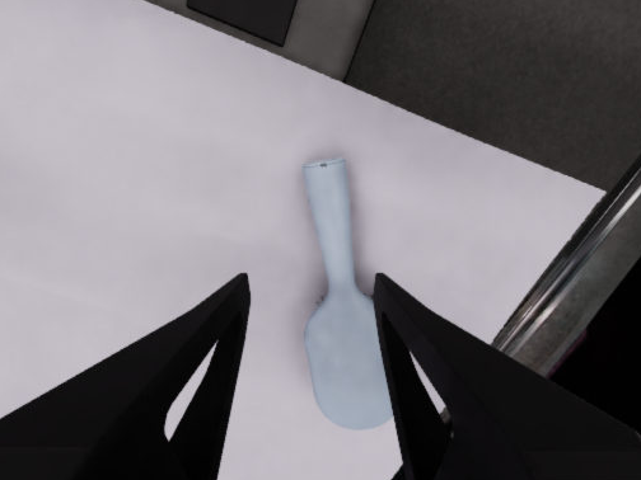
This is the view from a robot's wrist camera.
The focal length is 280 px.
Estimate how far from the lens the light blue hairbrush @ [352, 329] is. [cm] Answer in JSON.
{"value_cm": 21.6}
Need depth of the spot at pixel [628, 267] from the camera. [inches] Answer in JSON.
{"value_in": 38.0}
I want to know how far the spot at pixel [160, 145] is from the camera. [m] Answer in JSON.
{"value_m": 0.200}
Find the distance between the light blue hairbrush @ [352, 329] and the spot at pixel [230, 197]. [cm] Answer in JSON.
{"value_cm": 13.6}
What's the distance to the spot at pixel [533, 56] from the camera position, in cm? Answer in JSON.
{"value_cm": 72.5}
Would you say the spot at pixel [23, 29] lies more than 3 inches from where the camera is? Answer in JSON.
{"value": true}
